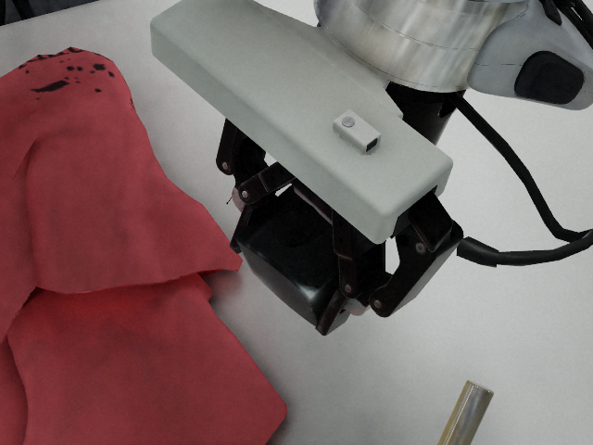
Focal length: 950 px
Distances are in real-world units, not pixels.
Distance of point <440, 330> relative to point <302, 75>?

313 mm

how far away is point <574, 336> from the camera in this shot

631 mm

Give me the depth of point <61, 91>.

665 mm

